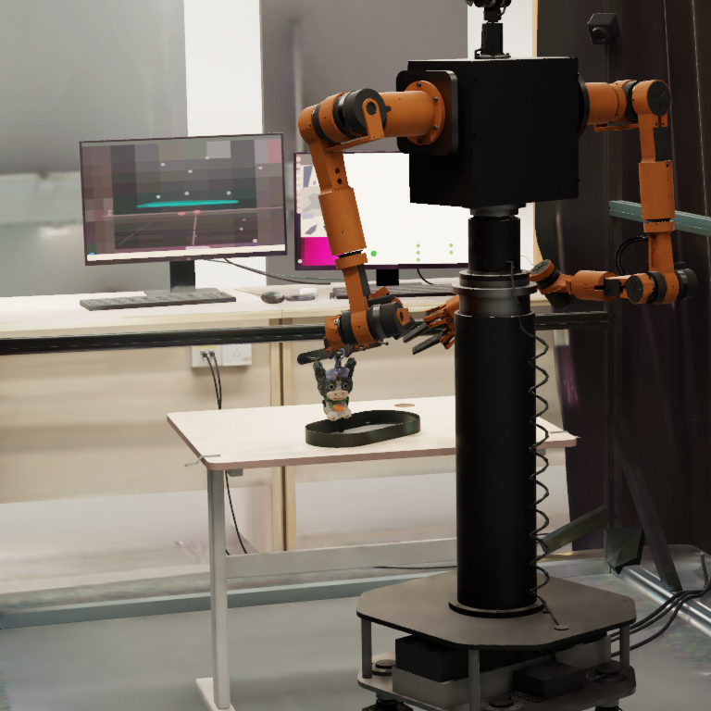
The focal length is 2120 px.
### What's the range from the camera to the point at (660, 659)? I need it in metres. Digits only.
5.14

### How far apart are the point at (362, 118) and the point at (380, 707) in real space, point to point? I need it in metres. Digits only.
1.23

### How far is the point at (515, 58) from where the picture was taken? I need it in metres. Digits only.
4.00

